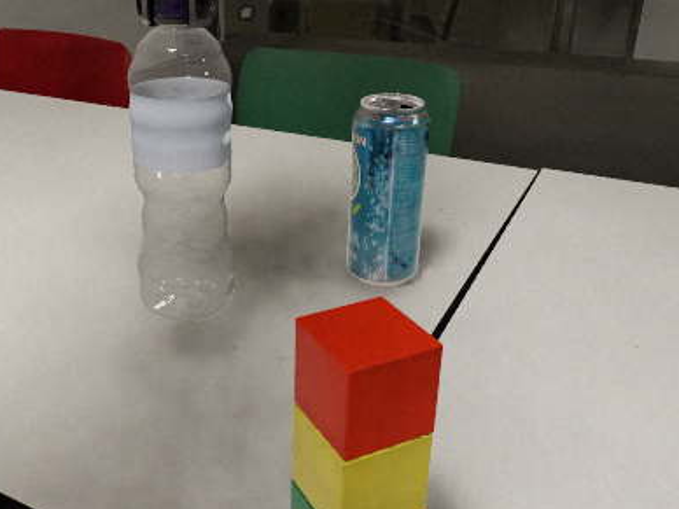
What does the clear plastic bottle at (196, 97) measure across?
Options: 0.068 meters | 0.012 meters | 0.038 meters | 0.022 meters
0.068 meters
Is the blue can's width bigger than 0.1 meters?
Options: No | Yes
No
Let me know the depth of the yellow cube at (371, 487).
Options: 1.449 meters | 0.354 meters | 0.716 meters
0.354 meters
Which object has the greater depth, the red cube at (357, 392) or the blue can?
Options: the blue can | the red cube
the blue can
